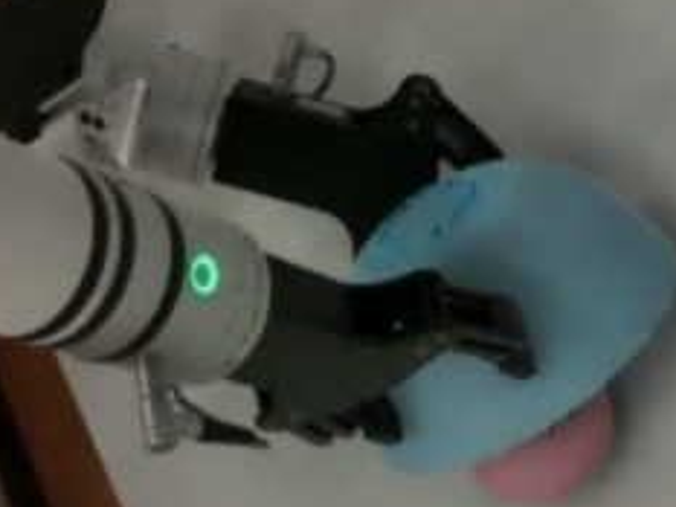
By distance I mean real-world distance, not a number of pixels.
Can you measure the spot at pixel (132, 505) to the spot at pixel (477, 146)? Use a full sentence.
Answer:
The actual distance between the spot at pixel (132, 505) and the spot at pixel (477, 146) is close to 272 mm.
So how far is the spot at pixel (100, 317) from the spot at pixel (456, 395)? Use a full sentence.
Answer:
The spot at pixel (456, 395) lies at a distance from the spot at pixel (100, 317) of about 218 mm.
At what distance from the camera does the spot at pixel (259, 230) appear? Use a full sentence.
Answer:
The z-distance from the camera to the spot at pixel (259, 230) is 1076 mm.
Which sits in front relative to the camera, the spot at pixel (132, 505) or the spot at pixel (456, 395)? Use a full sentence.
Answer:
Of the spot at pixel (132, 505) and the spot at pixel (456, 395), the shallower in depth is the spot at pixel (456, 395).
From the camera's point of view, is the spot at pixel (100, 317) or the spot at pixel (474, 108) farther away? Use a full sentence.
Answer:
From the camera's viewpoint, the farther of the spot at pixel (474, 108) and the spot at pixel (100, 317) is the spot at pixel (474, 108).
